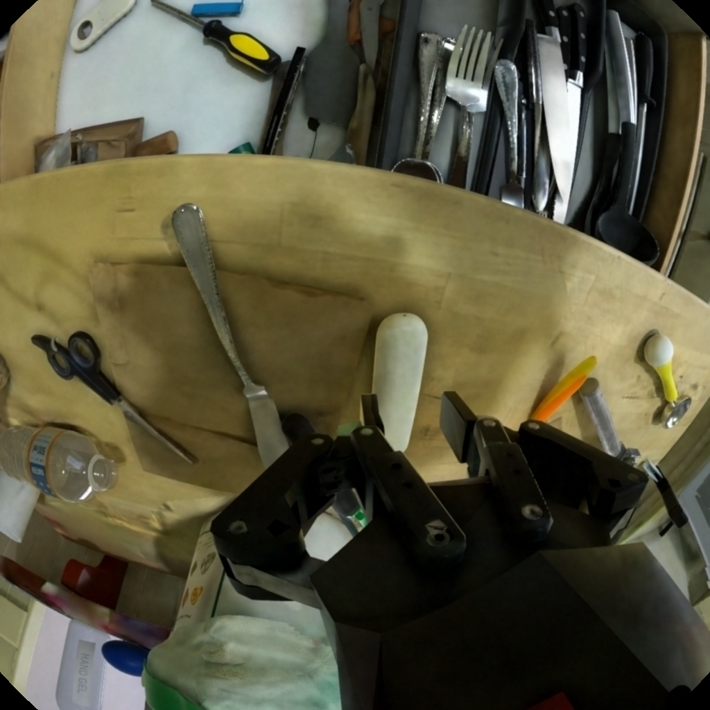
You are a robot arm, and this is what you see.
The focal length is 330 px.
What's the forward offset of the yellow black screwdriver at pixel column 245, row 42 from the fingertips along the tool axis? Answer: Approx. 11.4cm.
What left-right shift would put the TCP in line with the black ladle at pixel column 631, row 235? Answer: Right 31.4cm.
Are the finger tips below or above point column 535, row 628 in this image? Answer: Above.
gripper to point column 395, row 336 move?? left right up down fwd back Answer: Left 0.5cm, up 3.6cm, forward 1.1cm.
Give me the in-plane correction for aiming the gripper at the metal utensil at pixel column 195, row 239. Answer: Left 10.8cm, up 9.0cm.
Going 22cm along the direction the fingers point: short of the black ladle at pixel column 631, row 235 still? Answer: No.
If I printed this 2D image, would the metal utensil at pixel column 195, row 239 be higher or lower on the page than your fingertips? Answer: Higher.
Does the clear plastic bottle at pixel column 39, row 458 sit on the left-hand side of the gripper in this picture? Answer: Yes.
